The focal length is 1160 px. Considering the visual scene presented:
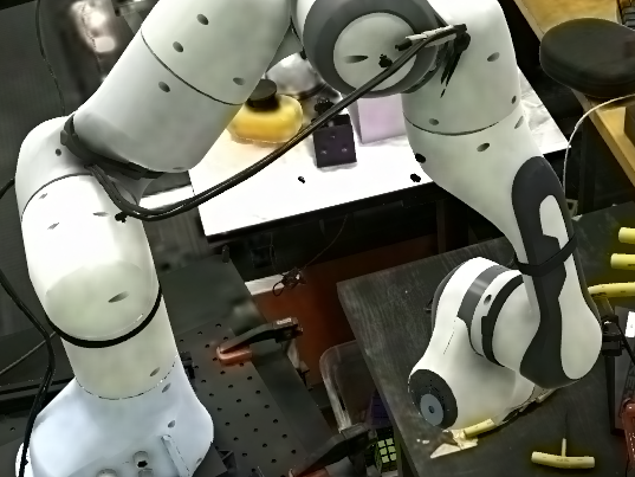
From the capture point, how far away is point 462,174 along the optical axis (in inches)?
41.91

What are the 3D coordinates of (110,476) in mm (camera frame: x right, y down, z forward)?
(-218, 250, 1211)

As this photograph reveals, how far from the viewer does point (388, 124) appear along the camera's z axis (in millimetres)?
2170

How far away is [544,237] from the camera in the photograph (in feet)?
3.544

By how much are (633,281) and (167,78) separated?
0.986 metres

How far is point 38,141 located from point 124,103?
147mm

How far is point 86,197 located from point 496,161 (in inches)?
14.56

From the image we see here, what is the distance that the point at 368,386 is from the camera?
238.3 cm

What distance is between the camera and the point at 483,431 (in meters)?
1.543

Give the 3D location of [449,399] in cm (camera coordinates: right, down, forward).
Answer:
(13.7, 16.6, 119.3)

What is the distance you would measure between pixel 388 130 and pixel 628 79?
0.449 metres

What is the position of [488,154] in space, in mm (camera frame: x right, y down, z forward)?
(155, -76, 1051)

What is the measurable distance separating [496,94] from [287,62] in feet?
4.244

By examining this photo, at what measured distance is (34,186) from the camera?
1.060 metres

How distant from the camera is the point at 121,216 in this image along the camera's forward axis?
0.987 metres

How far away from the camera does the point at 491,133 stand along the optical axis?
104.4 centimetres

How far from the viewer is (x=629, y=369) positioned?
5.130ft
